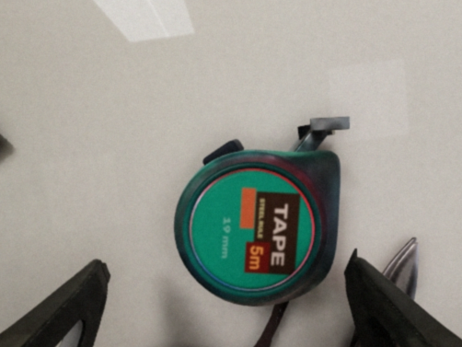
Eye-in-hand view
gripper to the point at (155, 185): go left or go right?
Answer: left
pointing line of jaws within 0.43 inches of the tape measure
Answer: No.
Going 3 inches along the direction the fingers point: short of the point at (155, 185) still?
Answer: No.
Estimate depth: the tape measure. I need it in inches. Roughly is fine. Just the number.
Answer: 4
